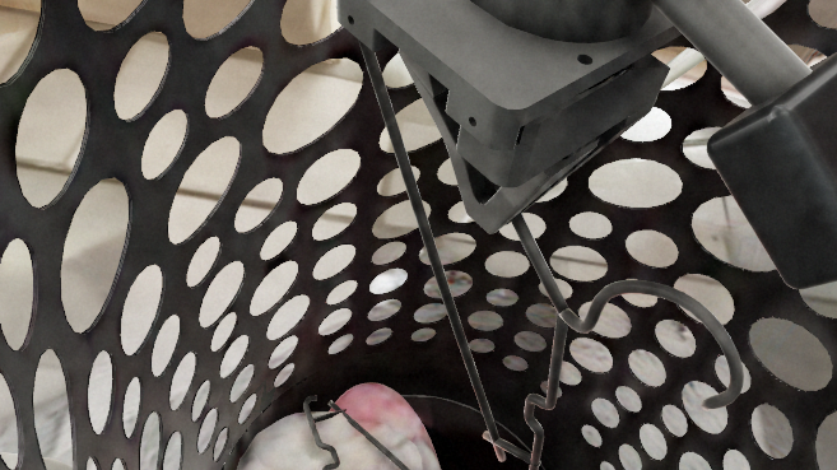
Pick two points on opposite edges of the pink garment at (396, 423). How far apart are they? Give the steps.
Actual span ≈ 9.0 cm
Opposite edges: (353, 387), (436, 457)
Apparent span = √((436 − 353)² + (457 − 387)²) = 109 px
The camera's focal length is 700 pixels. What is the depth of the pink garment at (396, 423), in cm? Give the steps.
Depth = focal length × actual span / apparent span = 700 × 9.0 / 109 = 57.8 cm
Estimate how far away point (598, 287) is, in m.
0.48
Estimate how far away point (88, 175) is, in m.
0.28
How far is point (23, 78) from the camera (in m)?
0.23
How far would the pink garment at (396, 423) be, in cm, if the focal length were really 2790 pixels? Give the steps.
Depth = focal length × actual span / apparent span = 2790 × 9.0 / 109 = 230.4 cm
